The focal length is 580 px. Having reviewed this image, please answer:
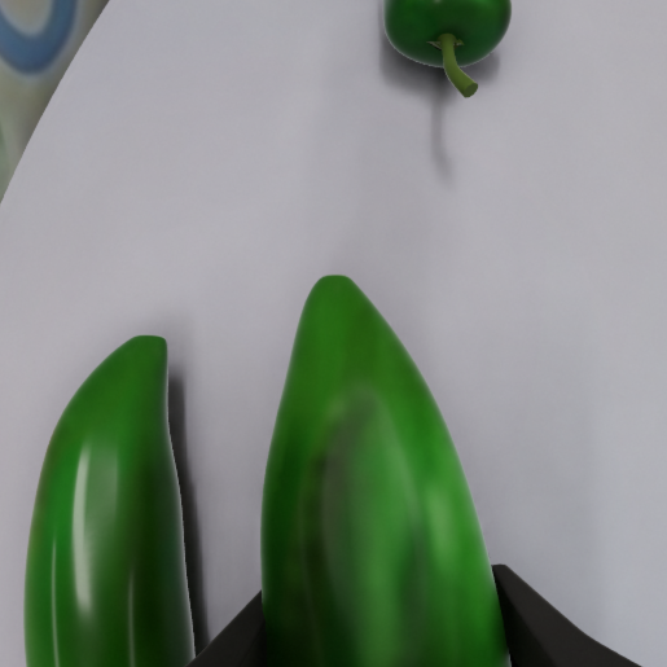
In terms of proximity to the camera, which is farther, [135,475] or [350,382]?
[135,475]

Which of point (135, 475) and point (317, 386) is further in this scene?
point (135, 475)

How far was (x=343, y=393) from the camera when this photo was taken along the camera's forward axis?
91mm

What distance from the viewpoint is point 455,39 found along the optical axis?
16.0 centimetres

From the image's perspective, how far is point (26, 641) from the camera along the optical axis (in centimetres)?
10.0

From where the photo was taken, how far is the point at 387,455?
0.087 meters

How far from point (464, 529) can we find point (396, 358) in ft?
0.099

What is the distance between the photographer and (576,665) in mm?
58

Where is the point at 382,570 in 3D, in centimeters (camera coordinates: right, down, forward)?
(0.7, 3.5, 8.0)

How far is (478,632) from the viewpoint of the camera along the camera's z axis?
0.077 meters

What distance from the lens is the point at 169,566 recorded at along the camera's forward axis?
0.113 meters

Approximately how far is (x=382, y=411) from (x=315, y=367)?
0.53 inches

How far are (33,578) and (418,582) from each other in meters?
0.081

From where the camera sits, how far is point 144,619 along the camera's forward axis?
0.338 ft

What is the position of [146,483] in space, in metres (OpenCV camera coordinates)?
(-0.040, 0.031, 0.115)

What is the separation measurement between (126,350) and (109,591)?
55 mm
